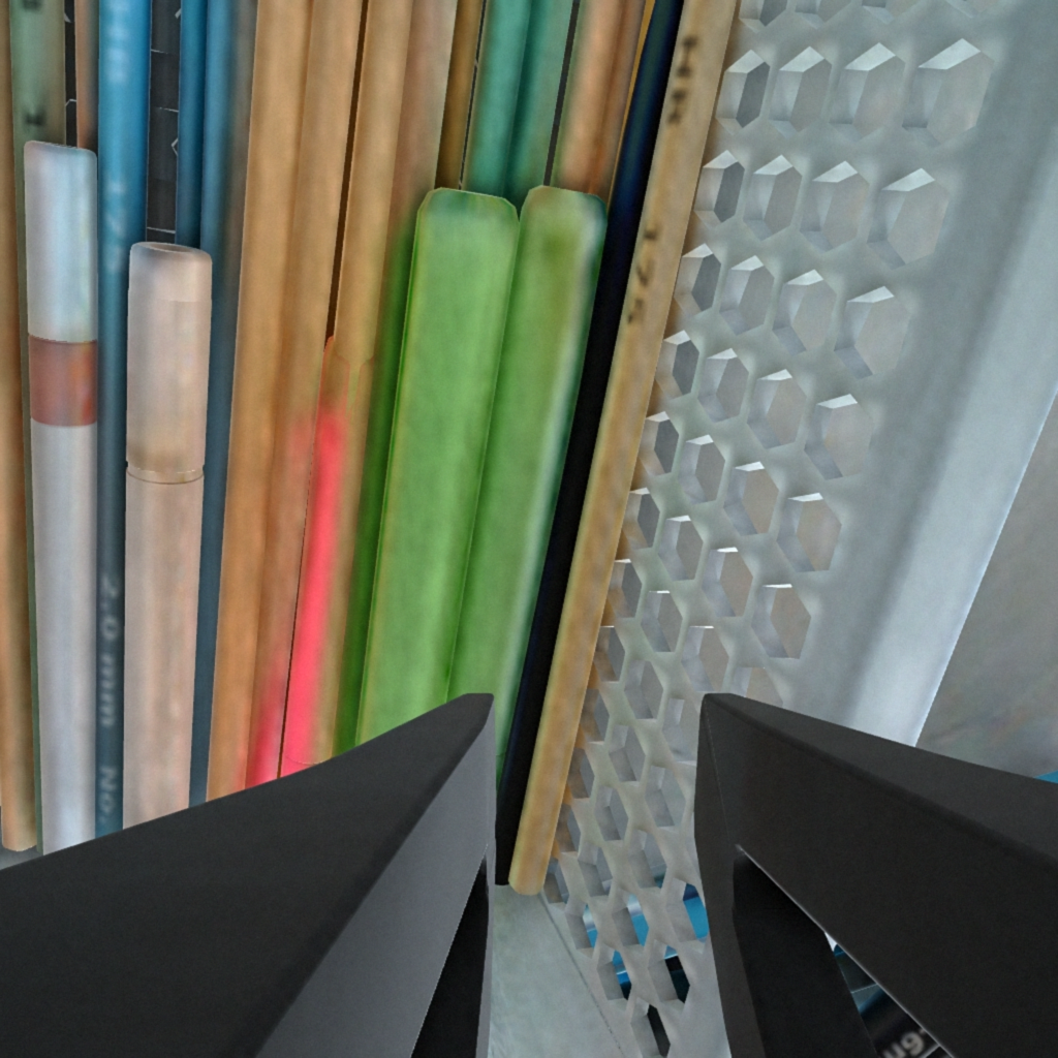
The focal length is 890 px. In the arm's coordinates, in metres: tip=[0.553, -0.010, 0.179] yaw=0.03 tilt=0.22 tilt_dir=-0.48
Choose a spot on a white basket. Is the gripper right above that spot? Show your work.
White basket: at (920, 487)
Spot straight below the gripper: (473, 462)
Gap right in the picture ≈ 0.045 m
Gap up in the picture ≈ 0.014 m (measured in the arm's xy plane; from this camera angle, the point appears below the landing spot)
Picture right, in the arm's axes = (cos(yaw), sin(yaw)) = (cos(0.03), sin(0.03)) = (1.000, 0.030)
Picture up, in the arm's axes = (-sin(yaw), cos(yaw)) = (-0.030, 1.000)
Move = gap right × picture right + gap up × picture up = 0.045 × (1.000, 0.030) + 0.014 × (-0.030, 1.000) = (0.045, 0.015) m
Target = tip + move = (0.553, -0.010) + (0.045, 0.015) = (0.598, 0.005) m
Distance to move = √(0.045² + 0.015²) = 0.047 m
Lined up (within 0.02 m)? 0.047 ≥ 0.02, so no
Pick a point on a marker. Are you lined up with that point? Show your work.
Marker: at (155, 389)
Spot straight below the gripper: (473, 462)
Gap right in the picture ≈ -0.050 m
Gap up in the picture ≈ 0.016 m
Picture right, in the arm's axes = (cos(yaw), sin(yaw)) = (cos(0.03), sin(0.03)) = (1.000, 0.030)
Picture up, in the arm's axes = (-sin(yaw), cos(yaw)) = (-0.030, 1.000)
Move = gap right × picture right + gap up × picture up = -0.050 × (1.000, 0.030) + 0.016 × (-0.030, 1.000) = (-0.050, 0.015) m
Target = tip + move = (0.553, -0.010) + (-0.050, 0.015) = (0.503, 0.005) m
Distance to move = √((-0.050)² + 0.015²) = 0.052 m
Lined up (within 0.02 m)? 0.052 ≥ 0.02, so no
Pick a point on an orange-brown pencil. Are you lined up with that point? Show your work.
Orange-brown pencil: at (254, 374)
Spot straight below the gripper: (473, 462)
Gap right in the picture ≈ -0.036 m
Gap up in the picture ≈ 0.017 m
Picture right, in the arm's axes = (cos(yaw), sin(yaw)) = (cos(0.03), sin(0.03)) = (1.000, 0.030)
Picture up, in the arm's axes = (-sin(yaw), cos(yaw)) = (-0.030, 1.000)
Move = gap right × picture right + gap up × picture up = -0.036 × (1.000, 0.030) + 0.017 × (-0.030, 1.000) = (-0.037, 0.016) m
Target = tip + move = (0.553, -0.010) + (-0.037, 0.016) = (0.516, 0.006) m
Distance to move = √((-0.037)² + 0.016²) = 0.040 m
Lined up (within 0.02 m)? 0.040 ≥ 0.02, so no
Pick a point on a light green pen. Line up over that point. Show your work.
Light green pen: at (469, 315)
Spot straight below the gripper: (473, 462)
Gap right in the picture ≈ 0.000 m
Gap up in the picture ≈ 0.026 m
Picture right, in the arm's axes = (cos(yaw), sin(yaw)) = (cos(0.03), sin(0.03)) = (1.000, 0.030)
Picture up, in the arm's axes = (-sin(yaw), cos(yaw)) = (-0.030, 1.000)
Move = gap right × picture right + gap up × picture up = 0.000 × (1.000, 0.030) + 0.026 × (-0.030, 1.000) = (-0.001, 0.026) m
Target = tip + move = (0.553, -0.010) + (-0.001, 0.026) = (0.552, 0.016) m
Distance to move = √((-0.001)² + 0.026²) = 0.026 m
Lined up before moving (within 0.02 m)? 0.026 ≥ 0.02, so no
